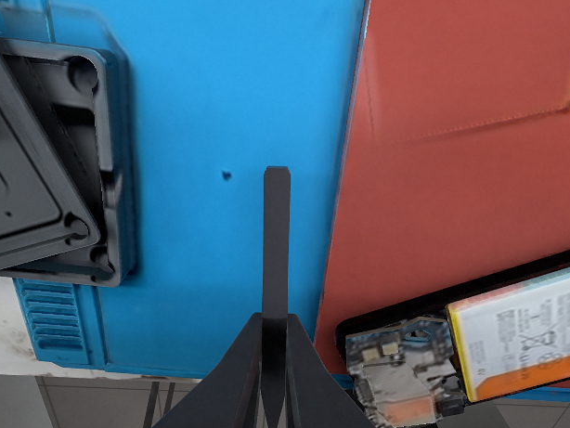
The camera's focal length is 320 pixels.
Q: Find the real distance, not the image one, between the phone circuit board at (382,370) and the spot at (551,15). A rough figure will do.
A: 14 cm
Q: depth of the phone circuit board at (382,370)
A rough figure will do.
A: 14 cm
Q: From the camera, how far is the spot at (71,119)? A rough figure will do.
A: 11 cm
